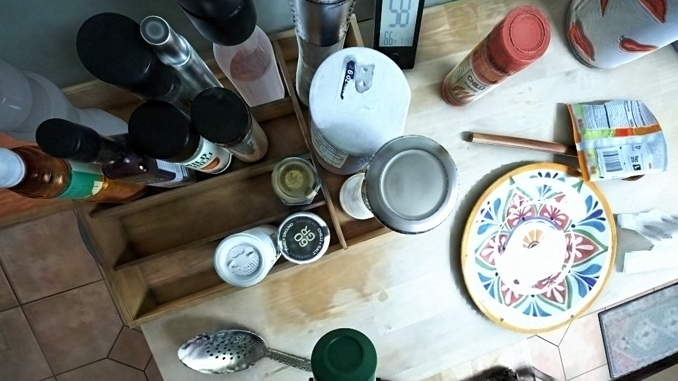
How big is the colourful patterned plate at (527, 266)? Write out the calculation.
Real span ≈ 26.6 cm
Opposite edges: (499, 325), (577, 170)
Apparent span = √((577 − 499)² + (325 − 170)²) = 174 px
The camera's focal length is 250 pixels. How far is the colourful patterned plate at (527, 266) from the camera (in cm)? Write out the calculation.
Distance = focal length × real span / apparent span = 250 × 26.6 / 174 = 38.2 cm
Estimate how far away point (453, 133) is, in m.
0.37
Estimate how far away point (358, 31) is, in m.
0.29
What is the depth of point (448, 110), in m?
0.36
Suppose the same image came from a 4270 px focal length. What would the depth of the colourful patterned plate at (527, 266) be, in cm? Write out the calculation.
Distance = focal length × real span / apparent span = 4270 × 26.6 / 174 = 652.8 cm
